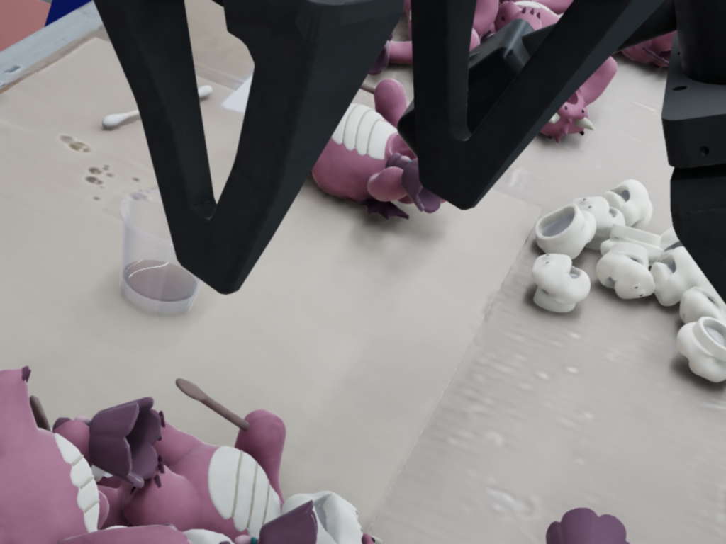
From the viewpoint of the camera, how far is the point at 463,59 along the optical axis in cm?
34.6

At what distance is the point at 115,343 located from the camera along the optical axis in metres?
0.534

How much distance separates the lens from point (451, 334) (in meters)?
0.597

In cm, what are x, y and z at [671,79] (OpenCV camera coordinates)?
(8.7, -5.4, 44.7)

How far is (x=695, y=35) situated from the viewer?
433 mm

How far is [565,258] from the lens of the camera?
2.099 feet

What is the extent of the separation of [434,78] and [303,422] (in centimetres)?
20.3

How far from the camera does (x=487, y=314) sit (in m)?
0.624

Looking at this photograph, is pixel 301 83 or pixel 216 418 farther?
pixel 216 418

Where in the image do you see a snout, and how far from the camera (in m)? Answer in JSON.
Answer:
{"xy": [629, 265], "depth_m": 0.652}

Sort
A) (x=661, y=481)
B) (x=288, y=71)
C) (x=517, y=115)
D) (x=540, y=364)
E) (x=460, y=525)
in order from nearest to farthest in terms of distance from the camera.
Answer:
(x=288, y=71) < (x=517, y=115) < (x=460, y=525) < (x=661, y=481) < (x=540, y=364)

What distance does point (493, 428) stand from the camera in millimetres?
556

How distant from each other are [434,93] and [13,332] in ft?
0.746

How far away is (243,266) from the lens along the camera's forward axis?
0.292 meters

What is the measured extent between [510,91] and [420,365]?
251 mm

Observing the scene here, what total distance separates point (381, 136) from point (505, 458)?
0.558 ft

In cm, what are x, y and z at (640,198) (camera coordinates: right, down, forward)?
(12.4, -3.3, 71.2)

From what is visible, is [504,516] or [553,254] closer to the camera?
[504,516]
